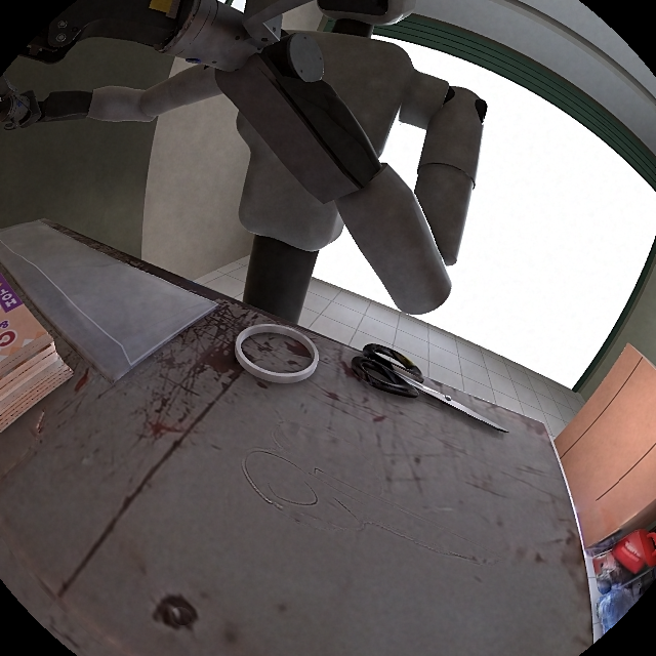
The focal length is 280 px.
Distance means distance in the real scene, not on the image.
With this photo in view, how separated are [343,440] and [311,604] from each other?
130 millimetres

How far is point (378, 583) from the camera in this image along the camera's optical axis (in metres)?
0.120

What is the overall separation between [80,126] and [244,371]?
1167 millimetres

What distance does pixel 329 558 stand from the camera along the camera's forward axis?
131 mm

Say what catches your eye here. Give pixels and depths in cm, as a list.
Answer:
- white tape roll (276,376): 24.5 cm
- black handled scissors (404,386): 28.1 cm
- translucent plastic sleeve (68,284): 21.8 cm

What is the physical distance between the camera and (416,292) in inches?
13.01

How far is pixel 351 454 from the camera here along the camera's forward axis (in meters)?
0.205

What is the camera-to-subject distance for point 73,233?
0.386 meters

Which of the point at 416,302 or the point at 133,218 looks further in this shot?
the point at 133,218

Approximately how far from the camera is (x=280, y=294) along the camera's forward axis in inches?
20.46

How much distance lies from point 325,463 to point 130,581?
0.155 m

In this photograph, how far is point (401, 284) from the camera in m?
0.328

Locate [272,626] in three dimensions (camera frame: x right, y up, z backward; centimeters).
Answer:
(-2.9, -15.4, -8.6)

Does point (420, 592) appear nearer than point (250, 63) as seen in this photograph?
Yes

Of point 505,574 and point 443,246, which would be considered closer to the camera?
point 505,574

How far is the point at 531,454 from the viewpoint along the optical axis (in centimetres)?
24.8

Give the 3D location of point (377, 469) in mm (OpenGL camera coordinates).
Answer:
(38, -109, -198)

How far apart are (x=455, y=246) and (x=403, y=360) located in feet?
0.532
